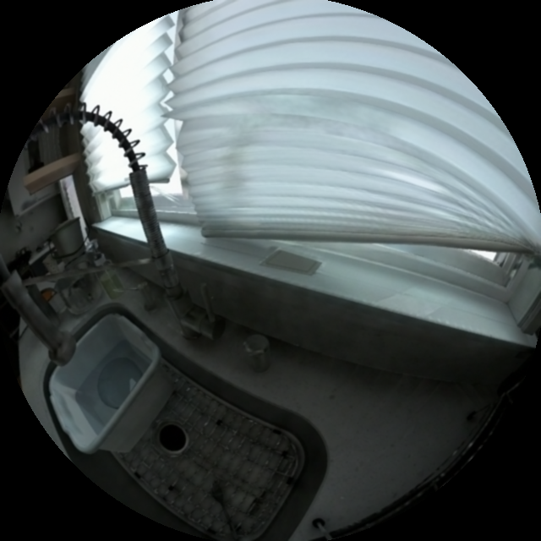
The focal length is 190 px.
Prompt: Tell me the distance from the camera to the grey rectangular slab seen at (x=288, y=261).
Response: About 11.2 in

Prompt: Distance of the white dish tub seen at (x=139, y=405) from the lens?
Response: About 11.4 in

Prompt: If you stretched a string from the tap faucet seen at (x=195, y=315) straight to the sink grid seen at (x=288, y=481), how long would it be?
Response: About 17.7 in

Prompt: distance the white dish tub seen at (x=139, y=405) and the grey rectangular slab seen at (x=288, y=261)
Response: About 18.5 in

